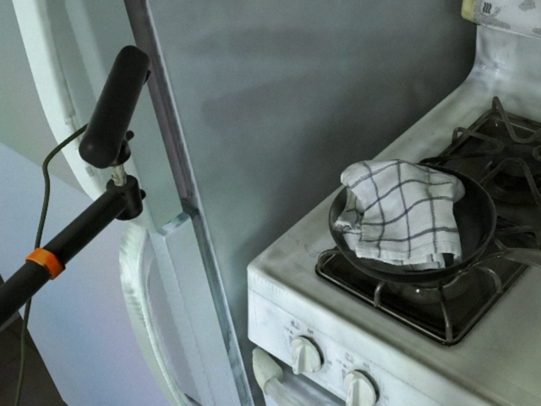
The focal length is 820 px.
(1) What's the camera's distance to the spot at pixel column 518, row 12? (Unit: cm)
Solution: 120.1 cm
(2) Can you estimate how far the spot at pixel column 373, row 119 is from the spot at pixel column 518, row 12? (Unit: cm)
Solution: 26.2 cm
(3) What depth does the camera see the burner knob located at column 357, row 384 at? (Unit: cm)
Solution: 98.9 cm
(4) How far is the stovetop located at column 440, row 341 from where the picture was taken? (Unit: cm)
Solution: 96.0 cm
